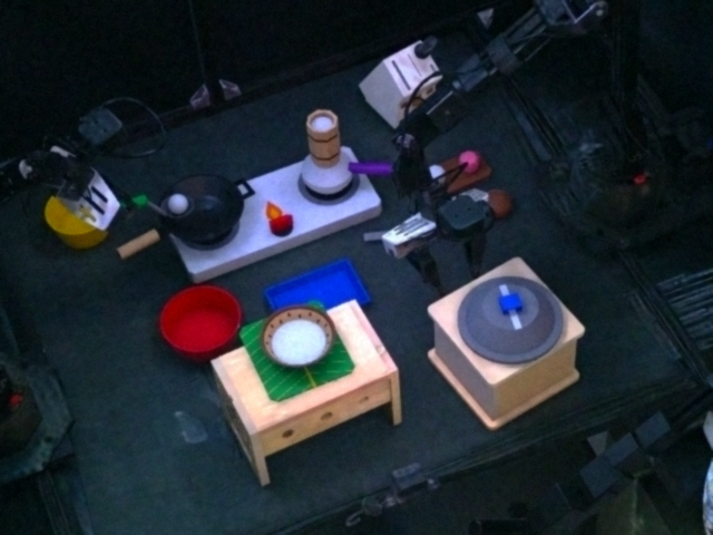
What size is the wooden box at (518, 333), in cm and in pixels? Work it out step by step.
Actual size ≈ 19.3 cm
Edges: (445, 377), (565, 306)
Apparent size = √((565 - 445)² + (377 - 306)²) = 139 px
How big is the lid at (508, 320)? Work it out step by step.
Actual size ≈ 13.6 cm
Edges: (458, 320), (563, 320)
Apparent size = 563 - 458 = 105 px
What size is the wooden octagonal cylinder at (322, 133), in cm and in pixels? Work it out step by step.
Actual size ≈ 8.4 cm
Edges: (320, 110), (327, 166)
Apparent size = √((327 - 320)² + (166 - 110)²) = 56 px
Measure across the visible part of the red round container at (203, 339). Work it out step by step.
Actual size ≈ 10.9 cm
Edges: (160, 324), (239, 324)
Apparent size = 239 - 160 = 79 px
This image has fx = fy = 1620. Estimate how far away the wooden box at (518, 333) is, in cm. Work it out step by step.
Distance = focal length · actual size / apparent size = 1620 · 19.3 / 139 = 224.9 cm
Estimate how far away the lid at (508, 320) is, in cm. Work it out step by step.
Distance = focal length · actual size / apparent size = 1620 · 13.6 / 105 = 209.8 cm
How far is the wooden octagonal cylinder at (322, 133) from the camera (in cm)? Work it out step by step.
Distance = focal length · actual size / apparent size = 1620 · 8.4 / 56 = 243.0 cm
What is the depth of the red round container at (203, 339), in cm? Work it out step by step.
Distance = focal length · actual size / apparent size = 1620 · 10.9 / 79 = 223.5 cm
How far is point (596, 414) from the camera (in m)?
2.140
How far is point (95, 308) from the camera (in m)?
2.297
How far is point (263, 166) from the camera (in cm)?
244.1
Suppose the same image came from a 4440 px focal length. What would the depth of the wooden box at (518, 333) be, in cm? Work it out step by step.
Distance = focal length · actual size / apparent size = 4440 · 19.3 / 139 = 616.5 cm
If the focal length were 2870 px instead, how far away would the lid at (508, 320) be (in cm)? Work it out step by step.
Distance = focal length · actual size / apparent size = 2870 · 13.6 / 105 = 371.7 cm
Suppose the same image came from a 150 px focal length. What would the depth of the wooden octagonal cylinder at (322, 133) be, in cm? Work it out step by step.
Distance = focal length · actual size / apparent size = 150 · 8.4 / 56 = 22.5 cm
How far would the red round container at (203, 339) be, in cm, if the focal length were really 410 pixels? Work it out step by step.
Distance = focal length · actual size / apparent size = 410 · 10.9 / 79 = 56.6 cm
